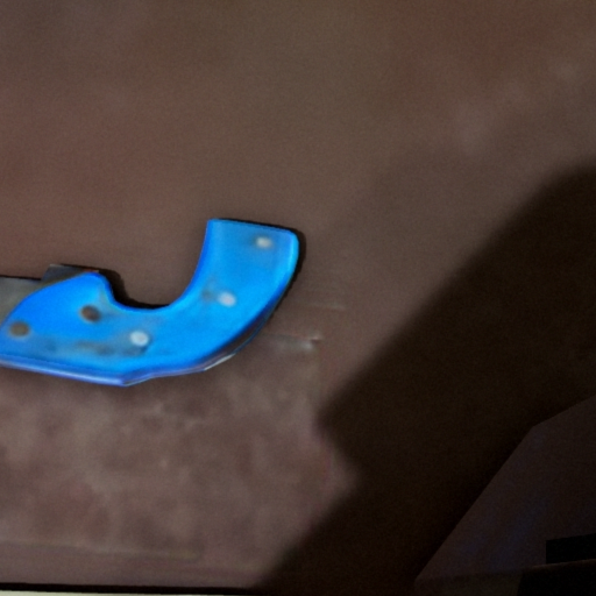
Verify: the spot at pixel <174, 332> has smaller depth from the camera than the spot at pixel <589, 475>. No
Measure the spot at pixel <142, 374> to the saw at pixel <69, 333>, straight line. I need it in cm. My estimate is 3.9 cm.
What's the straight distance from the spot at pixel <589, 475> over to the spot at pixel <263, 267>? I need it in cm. They're about 21.0 cm apart.
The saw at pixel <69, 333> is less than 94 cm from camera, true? Yes
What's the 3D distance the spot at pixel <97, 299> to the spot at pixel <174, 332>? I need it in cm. About 4.0 cm apart.
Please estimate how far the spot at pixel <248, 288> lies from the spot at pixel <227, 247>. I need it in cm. It's about 2.4 cm.
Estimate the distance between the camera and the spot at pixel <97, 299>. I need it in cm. Depth: 41.7 cm.
